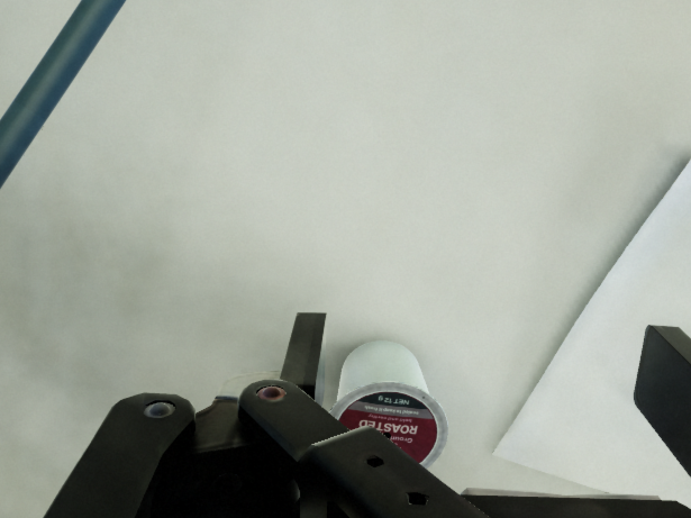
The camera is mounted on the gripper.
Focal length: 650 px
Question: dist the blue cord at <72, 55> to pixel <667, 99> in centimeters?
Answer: about 21.6 cm

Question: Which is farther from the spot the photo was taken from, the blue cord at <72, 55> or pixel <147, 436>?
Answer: the blue cord at <72, 55>

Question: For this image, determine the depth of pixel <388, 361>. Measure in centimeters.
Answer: about 28.0 cm

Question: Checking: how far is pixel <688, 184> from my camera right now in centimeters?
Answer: about 26.5 cm

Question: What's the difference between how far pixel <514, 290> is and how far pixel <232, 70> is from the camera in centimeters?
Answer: about 4.0 cm

